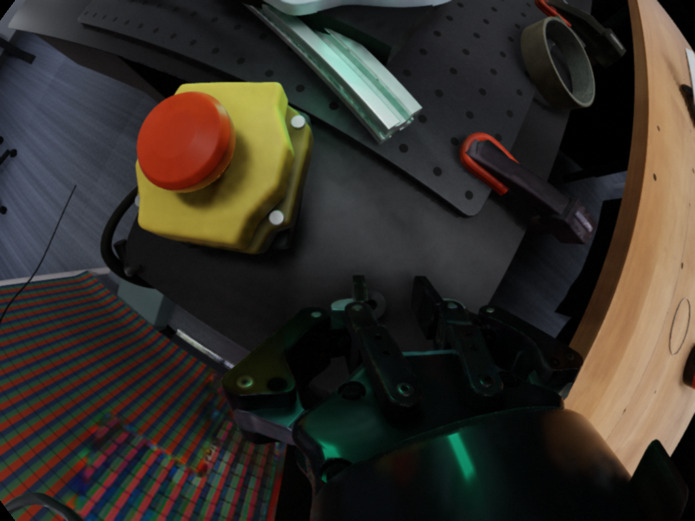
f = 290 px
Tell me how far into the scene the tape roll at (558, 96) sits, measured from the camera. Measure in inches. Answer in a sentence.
The tape roll at (558, 96) sits 6 inches from the camera.
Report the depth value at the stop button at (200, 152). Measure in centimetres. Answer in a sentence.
Along the camera's viewing axis, the stop button at (200, 152) is 9 centimetres out.
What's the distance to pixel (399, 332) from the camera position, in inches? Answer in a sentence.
Relative to the camera, pixel (399, 332) sits at a depth of 7 inches.
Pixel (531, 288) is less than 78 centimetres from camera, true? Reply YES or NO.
NO
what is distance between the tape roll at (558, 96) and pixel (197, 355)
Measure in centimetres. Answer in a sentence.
Measured point to point, the tape roll at (558, 96) and pixel (197, 355) are 125 centimetres apart.
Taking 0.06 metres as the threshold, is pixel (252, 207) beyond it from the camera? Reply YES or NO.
YES
